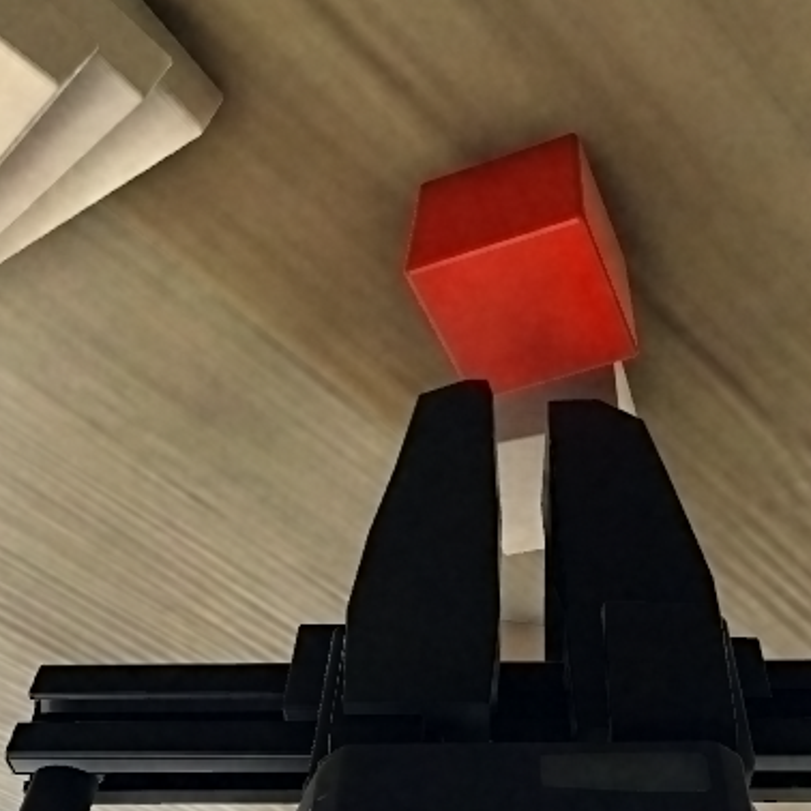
How far are the fingers' ends from the red cube at pixel (531, 271) in centimetres? Just the number. 2.6
